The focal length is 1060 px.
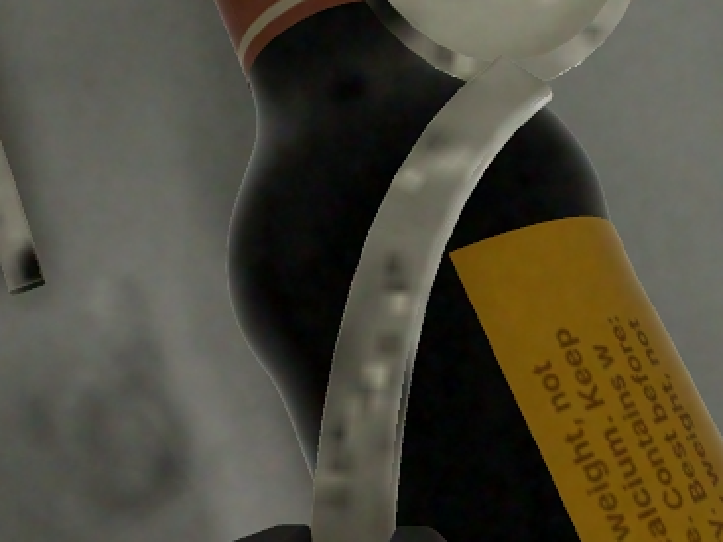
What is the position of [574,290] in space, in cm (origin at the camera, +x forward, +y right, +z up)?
(14.2, 2.9, -0.3)

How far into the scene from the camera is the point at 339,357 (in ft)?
0.279

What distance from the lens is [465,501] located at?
0.134 m

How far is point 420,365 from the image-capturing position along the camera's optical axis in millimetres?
139

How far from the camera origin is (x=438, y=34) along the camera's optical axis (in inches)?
3.92

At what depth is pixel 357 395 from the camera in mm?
84

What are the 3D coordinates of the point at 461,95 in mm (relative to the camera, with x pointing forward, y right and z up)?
(93, 9, 16)

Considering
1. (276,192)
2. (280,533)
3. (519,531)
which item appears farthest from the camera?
(276,192)

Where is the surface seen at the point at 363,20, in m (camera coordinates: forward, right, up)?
(0.170, 0.000, 0.040)

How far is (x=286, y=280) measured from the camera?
0.490ft

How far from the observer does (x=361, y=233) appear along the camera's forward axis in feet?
0.469

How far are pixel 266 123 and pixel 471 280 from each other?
4.8 cm

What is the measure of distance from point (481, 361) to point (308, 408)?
1.13 inches

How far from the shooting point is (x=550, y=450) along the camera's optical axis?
13.2 cm

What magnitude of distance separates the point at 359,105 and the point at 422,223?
68 mm

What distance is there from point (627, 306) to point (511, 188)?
0.024 metres

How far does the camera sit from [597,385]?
5.37 inches

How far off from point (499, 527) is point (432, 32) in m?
0.064

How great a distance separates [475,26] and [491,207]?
0.045 meters

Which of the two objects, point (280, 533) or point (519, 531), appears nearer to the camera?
point (280, 533)

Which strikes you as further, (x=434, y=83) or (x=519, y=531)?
(x=434, y=83)

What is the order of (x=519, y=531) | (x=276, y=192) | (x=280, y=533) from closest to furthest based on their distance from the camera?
(x=280, y=533) → (x=519, y=531) → (x=276, y=192)
